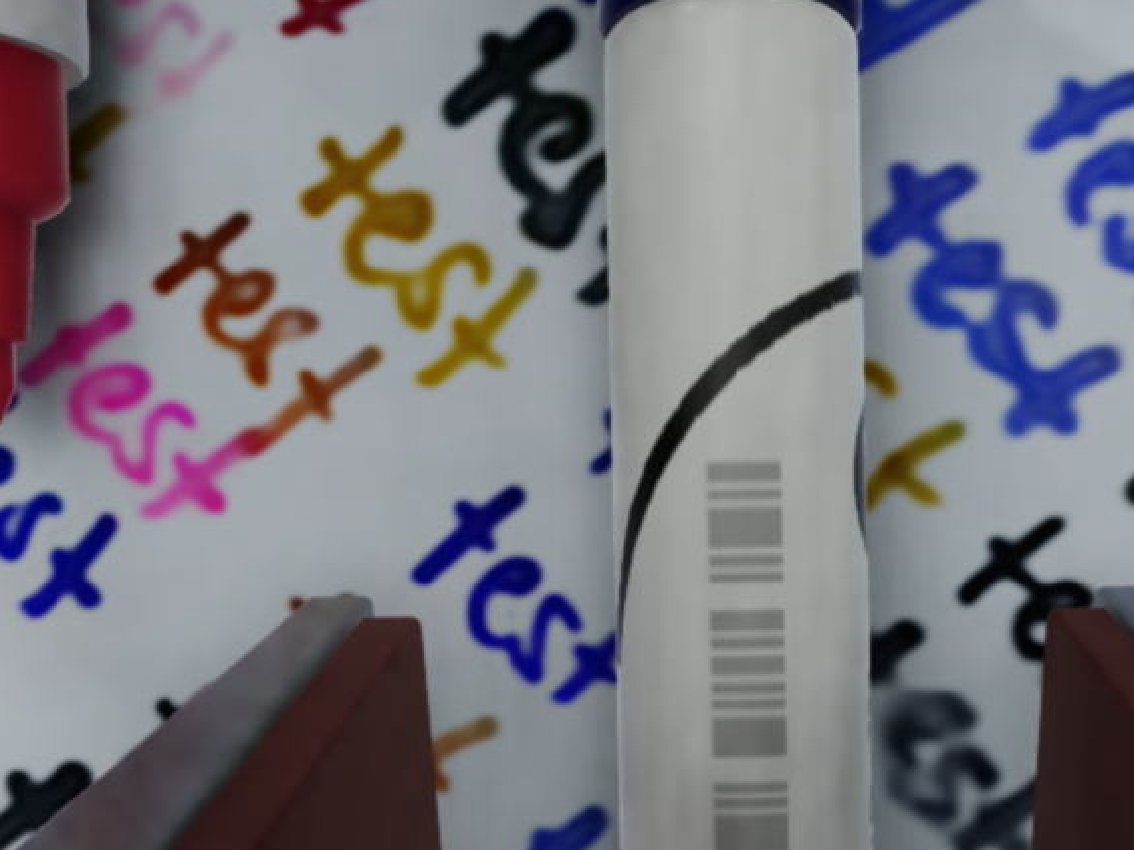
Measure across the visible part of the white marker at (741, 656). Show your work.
Actual span: about 1.5 cm
Edge pixels: (616, 659), (869, 654)
Span in the image = sqrt((869 - 616)^2 + (659 - 654)^2) = 253 px
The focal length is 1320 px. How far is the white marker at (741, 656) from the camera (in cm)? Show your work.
Distance = focal length * actual span / span in the image = 1320 * 1.5 / 253 = 7.8 cm
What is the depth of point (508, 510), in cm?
10.7
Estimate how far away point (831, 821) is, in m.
0.08
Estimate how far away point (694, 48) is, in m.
0.07
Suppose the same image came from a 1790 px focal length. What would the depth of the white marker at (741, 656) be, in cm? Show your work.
Distance = focal length * actual span / span in the image = 1790 * 1.5 / 253 = 10.6 cm
